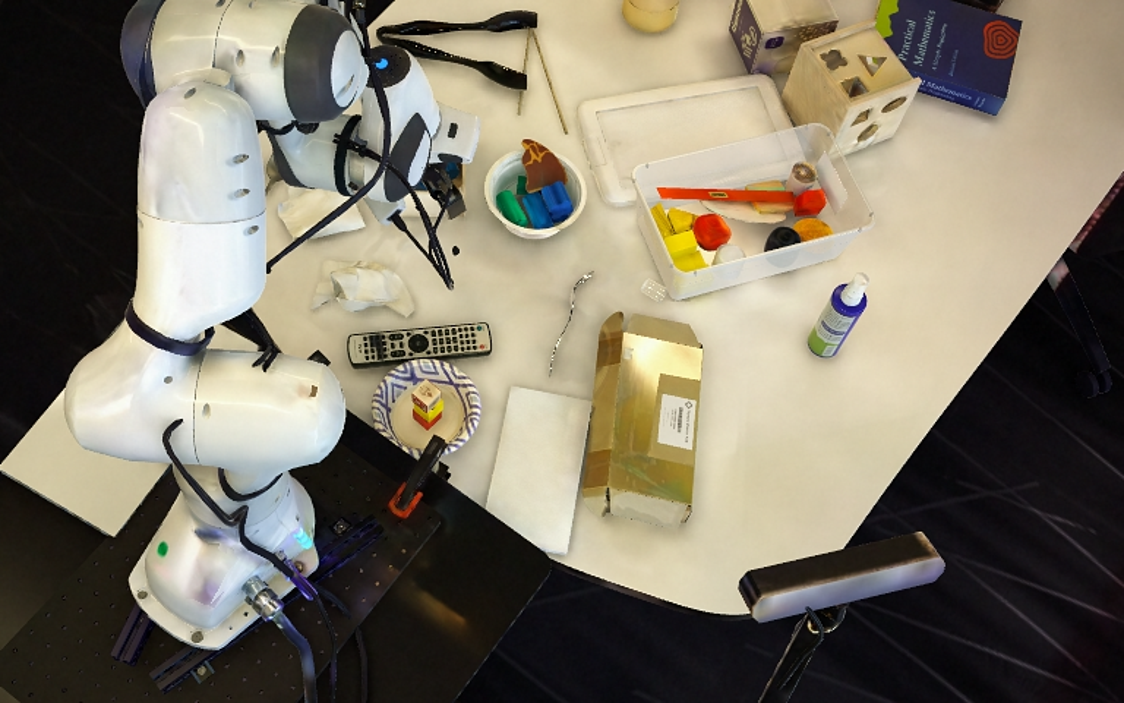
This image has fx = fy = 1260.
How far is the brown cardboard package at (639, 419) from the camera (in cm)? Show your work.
Real span ≈ 14.9 cm
Opposite edges: (591, 414), (697, 426)
Apparent span = √((697 - 591)² + (426 - 414)²) = 107 px
Depth = focal length × real span / apparent span = 1260 × 14.9 / 107 = 175.5 cm
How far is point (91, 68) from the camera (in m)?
2.938
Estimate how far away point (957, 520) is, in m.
2.600
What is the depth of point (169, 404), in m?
1.133
